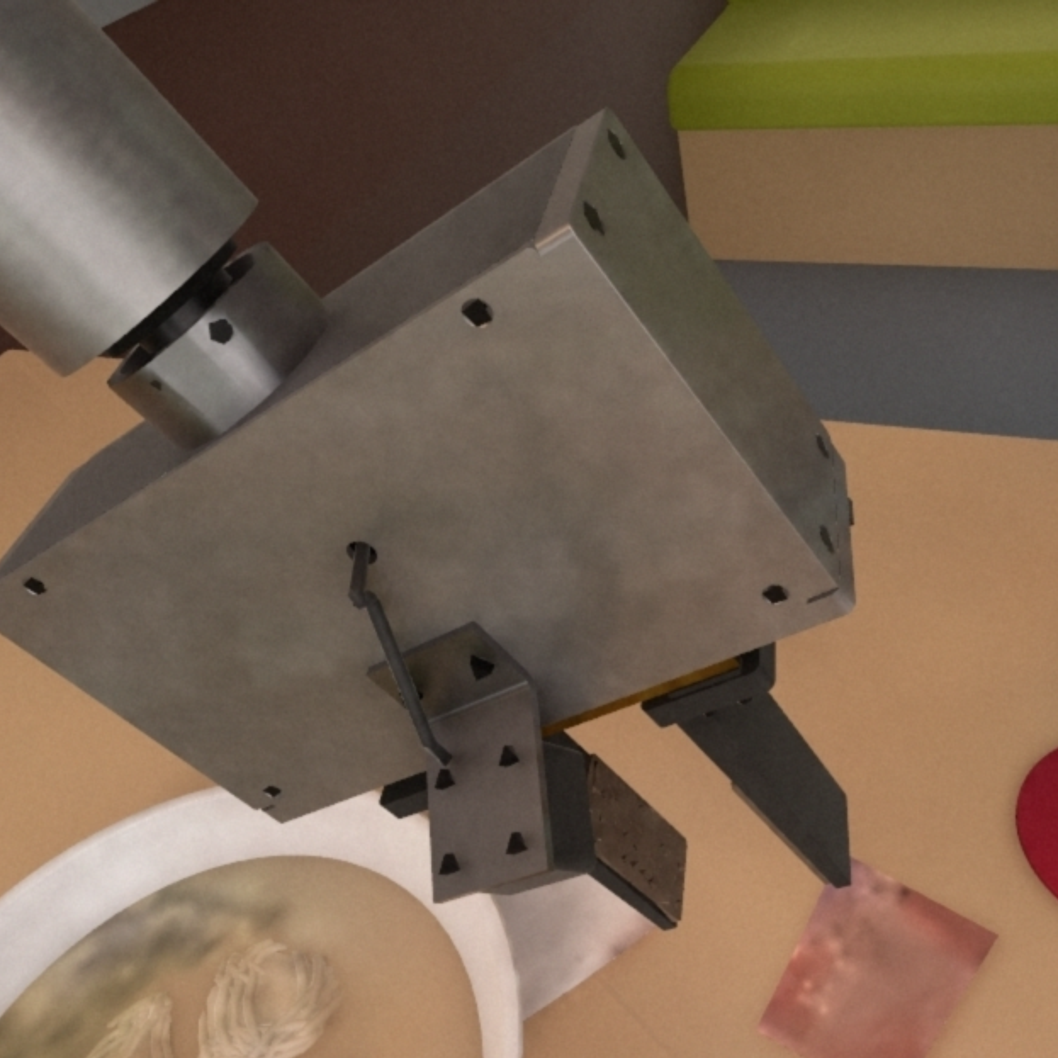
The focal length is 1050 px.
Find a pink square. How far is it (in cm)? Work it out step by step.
Position in the image: (880, 1004)
Opposite edges: (799, 940), (945, 1020)
Apparent span = √((945 - 799)² + (1020 - 940)²) = 166 px
Real span ≈ 5.8 cm
Depth = focal length × real span / apparent span = 1050 × 5.8 / 166 = 36.7 cm
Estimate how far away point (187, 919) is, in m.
0.363
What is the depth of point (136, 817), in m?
0.367
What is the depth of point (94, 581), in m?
0.193
